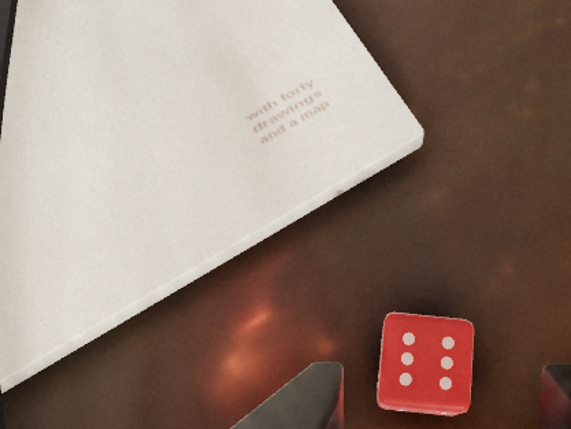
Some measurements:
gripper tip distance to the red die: 11 millimetres
